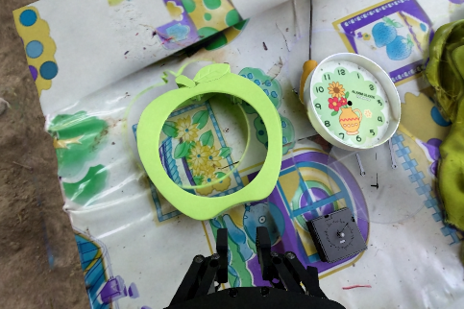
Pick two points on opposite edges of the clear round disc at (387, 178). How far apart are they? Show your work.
Actual span: about 12.1 cm
Edge pixels: (333, 192), (431, 168)
Span in pixels = sqrt((431 - 333)^2 + (192 - 168)^2) = 101 px
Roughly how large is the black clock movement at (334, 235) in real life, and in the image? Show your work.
Actual span: about 5.2 cm
Edge pixels: (314, 244), (358, 226)
Span in pixels = sqrt((358 - 314)^2 + (244 - 226)^2) = 48 px
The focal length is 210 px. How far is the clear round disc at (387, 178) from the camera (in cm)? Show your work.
Distance from the camera = focal length * actual span / span in pixels = 210 * 12.1 / 101 = 25.2 cm
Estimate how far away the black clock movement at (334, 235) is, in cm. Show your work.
Distance from the camera = focal length * actual span / span in pixels = 210 * 5.2 / 48 = 22.8 cm
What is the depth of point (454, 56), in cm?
23.8
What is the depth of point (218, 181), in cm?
25.8
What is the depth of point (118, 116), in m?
0.276
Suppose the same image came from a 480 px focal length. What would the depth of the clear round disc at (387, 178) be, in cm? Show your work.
Distance from the camera = focal length * actual span / span in pixels = 480 * 12.1 / 101 = 57.5 cm
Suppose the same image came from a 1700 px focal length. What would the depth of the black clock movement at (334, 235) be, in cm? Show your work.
Distance from the camera = focal length * actual span / span in pixels = 1700 * 5.2 / 48 = 184.2 cm
